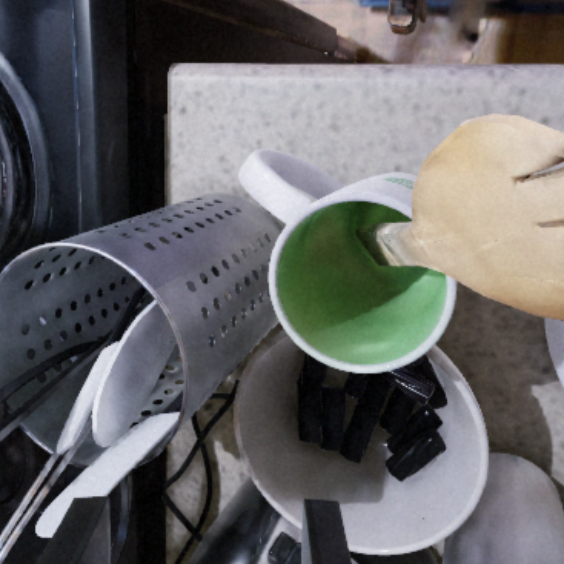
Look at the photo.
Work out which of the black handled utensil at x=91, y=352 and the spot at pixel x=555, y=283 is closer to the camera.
the spot at pixel x=555, y=283

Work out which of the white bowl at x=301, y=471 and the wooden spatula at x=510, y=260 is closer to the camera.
the wooden spatula

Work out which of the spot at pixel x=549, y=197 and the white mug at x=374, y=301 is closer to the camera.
the spot at pixel x=549, y=197

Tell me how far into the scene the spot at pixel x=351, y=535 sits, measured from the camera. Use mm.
394 millimeters

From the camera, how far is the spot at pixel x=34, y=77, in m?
0.405 meters

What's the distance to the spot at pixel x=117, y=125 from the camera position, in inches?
15.9 inches

